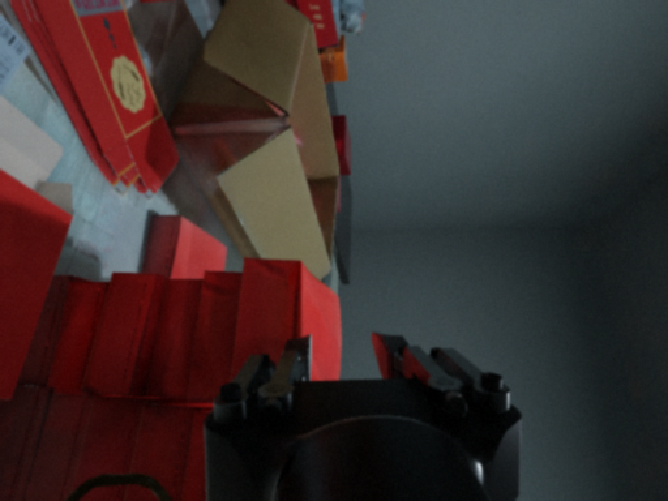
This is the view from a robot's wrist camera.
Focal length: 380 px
is the big cardboard box at <282, 146> nearer to camera compared to the flattened red cartons at <89, 47>
A: No B: Yes
Answer: A: No
How far from the camera would you say the red box at <127, 312> is?
A: 187 mm B: 317 mm
Answer: B: 317 mm
Judging by depth only, is pixel <232, 411> nearer to the viewer than pixel <253, 299>?
A: Yes B: No
Answer: A: Yes
camera to pixel <230, 110> distance pls
A: 571 mm B: 1159 mm
Answer: A: 571 mm
